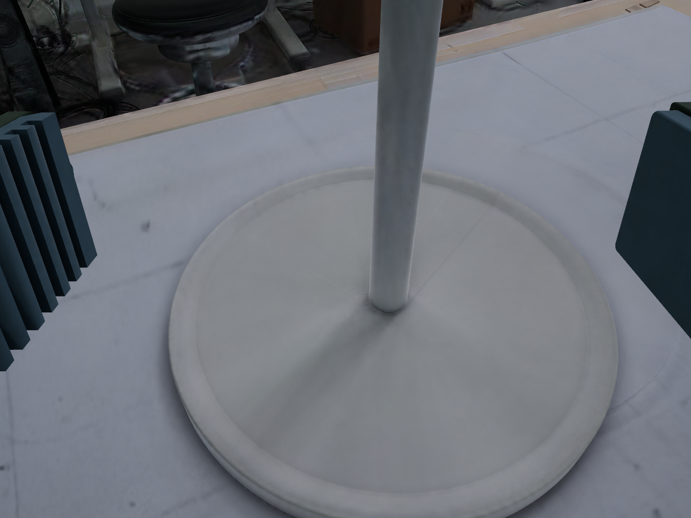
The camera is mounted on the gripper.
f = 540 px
**Would you say the white stand at pixel column 282, row 338 sits under 10 cm away from the camera? Format: JSON**
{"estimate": false}

**Work out whether the point at column 241, row 151 or the point at column 674, row 219 is the more distant one. Format: JSON**
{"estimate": "point at column 241, row 151"}

**For this image, determine the depth of the point at column 267, row 510. Measure in centimetres. Format: JSON**
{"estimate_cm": 20.3}

**Tell me how far into the scene the point at column 356, row 414 sits, measured from the camera. Measure in centimetres. Format: JSON**
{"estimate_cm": 21.8}

**The point at column 182, row 241 and the point at column 137, row 502: which is further from the camera? Format: JSON**
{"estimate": "point at column 182, row 241"}

**depth from camera for the point at column 44, row 116
Measure in centimetres. Format: JSON**
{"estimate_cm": 7.5}

**how far between the white stand at pixel column 282, row 338 and the point at column 44, row 116
Measure in centimetres. Format: JSON**
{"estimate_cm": 17.8}

